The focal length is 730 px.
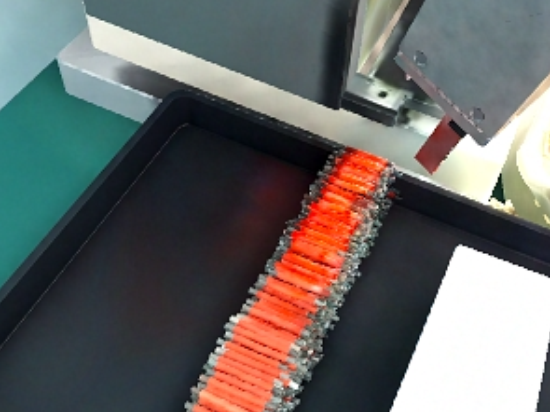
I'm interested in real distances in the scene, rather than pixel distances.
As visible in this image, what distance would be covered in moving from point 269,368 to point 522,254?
194mm

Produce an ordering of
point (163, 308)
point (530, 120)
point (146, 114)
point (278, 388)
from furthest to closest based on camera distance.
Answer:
point (146, 114), point (530, 120), point (163, 308), point (278, 388)

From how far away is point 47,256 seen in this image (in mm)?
440

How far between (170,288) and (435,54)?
0.27m

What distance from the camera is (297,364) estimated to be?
0.39m

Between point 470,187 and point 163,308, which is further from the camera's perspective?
point 470,187

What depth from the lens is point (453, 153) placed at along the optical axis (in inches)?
18.83

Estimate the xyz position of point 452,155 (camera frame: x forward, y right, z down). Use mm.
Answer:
(480, 119, -34)

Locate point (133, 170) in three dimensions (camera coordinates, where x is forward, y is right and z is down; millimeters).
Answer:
(492, -89, -23)

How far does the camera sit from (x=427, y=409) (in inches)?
13.76

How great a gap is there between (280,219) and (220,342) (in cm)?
11.4

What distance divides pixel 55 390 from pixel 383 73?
0.910 ft

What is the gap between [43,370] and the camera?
42.2 cm

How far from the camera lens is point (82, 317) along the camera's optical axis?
44.1 centimetres

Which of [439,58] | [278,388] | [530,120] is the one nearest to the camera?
[439,58]

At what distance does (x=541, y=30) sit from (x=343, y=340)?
27.9cm

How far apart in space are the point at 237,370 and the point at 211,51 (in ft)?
0.73

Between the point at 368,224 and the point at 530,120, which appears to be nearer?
the point at 368,224

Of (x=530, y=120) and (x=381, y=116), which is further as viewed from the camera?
(x=530, y=120)

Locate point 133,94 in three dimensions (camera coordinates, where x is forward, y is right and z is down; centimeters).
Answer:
(55.2, -10.0, -8.1)

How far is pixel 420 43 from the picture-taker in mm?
224

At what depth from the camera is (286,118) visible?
0.53 m

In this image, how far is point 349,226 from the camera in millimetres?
436
